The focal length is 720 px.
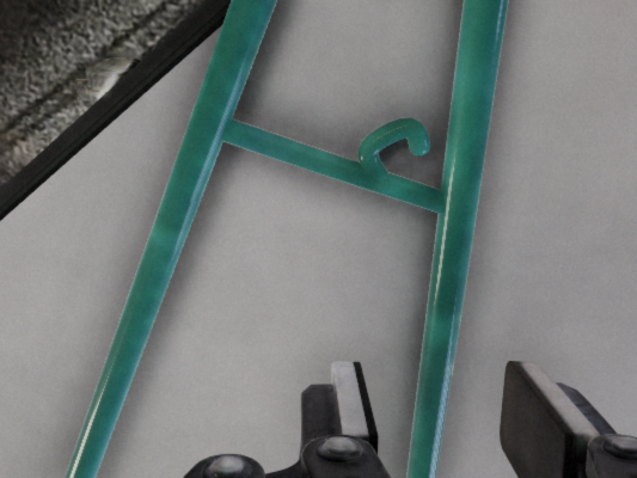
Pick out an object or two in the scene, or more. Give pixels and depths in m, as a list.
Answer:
- green coat hanger (133, 338): 0.167 m

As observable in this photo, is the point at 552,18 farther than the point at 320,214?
No

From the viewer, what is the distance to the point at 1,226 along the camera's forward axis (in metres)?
0.162

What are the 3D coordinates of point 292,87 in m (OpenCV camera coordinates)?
(-0.005, -0.031, 0.146)

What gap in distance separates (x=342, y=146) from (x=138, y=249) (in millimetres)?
54

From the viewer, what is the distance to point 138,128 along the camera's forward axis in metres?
0.149

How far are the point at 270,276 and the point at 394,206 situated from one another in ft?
0.113

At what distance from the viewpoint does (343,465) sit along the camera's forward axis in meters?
0.113

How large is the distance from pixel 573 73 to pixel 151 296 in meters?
0.101

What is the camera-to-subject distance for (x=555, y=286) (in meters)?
0.175

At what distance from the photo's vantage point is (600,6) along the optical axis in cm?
13.9

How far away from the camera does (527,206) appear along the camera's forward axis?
0.533 ft

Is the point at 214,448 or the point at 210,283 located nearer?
the point at 210,283

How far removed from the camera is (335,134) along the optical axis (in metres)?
0.152

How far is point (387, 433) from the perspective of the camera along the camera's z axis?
0.663 feet

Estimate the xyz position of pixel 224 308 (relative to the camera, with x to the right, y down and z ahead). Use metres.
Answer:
(-0.023, 0.017, 0.176)

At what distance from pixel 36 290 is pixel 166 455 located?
2.56 inches

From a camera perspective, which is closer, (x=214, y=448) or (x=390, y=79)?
(x=390, y=79)
